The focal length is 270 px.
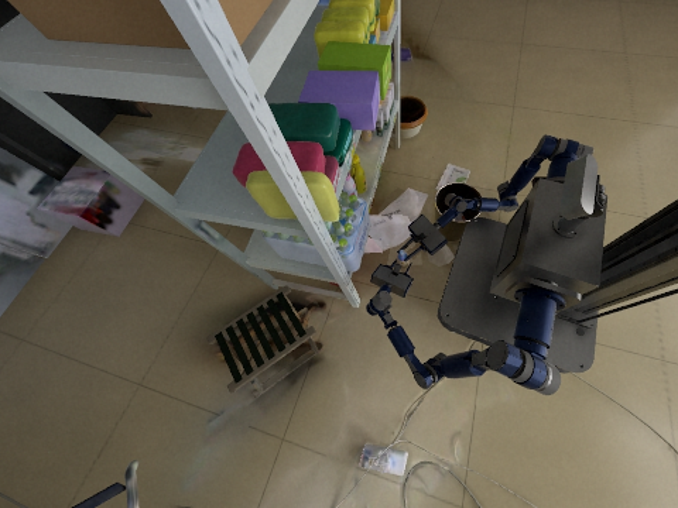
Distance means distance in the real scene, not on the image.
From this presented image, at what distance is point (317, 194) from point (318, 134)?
19.8 centimetres

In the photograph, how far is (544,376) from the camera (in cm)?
54.8

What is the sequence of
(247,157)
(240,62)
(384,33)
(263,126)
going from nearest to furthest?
(240,62) < (263,126) < (247,157) < (384,33)

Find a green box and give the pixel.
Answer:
(367,52)

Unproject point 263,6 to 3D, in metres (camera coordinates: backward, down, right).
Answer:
(-0.447, -0.388, -0.110)

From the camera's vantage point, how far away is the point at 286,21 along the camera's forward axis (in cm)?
45.9

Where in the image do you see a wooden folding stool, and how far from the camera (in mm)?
(246, 370), 1142 mm

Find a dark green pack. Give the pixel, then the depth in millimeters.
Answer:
(341,154), 817 millimeters

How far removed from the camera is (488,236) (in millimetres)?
1083

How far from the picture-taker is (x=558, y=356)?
2.773 ft

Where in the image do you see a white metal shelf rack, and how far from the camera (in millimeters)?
[212,191], 907 millimeters

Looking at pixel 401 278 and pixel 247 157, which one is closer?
pixel 247 157

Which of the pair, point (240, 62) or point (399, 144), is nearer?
point (240, 62)

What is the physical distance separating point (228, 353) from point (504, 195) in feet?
4.43

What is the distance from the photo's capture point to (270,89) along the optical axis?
1.08 meters

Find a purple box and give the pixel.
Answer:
[349,102]

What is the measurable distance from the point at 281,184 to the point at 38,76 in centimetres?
39.6

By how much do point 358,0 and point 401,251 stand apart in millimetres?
924

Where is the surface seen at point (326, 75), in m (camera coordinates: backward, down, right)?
(-0.892, -0.579, -0.026)

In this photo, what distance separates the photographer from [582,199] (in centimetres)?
47.0

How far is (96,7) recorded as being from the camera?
430 mm

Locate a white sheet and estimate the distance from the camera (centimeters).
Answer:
(410, 203), 162.5 centimeters

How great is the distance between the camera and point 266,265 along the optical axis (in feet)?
4.11
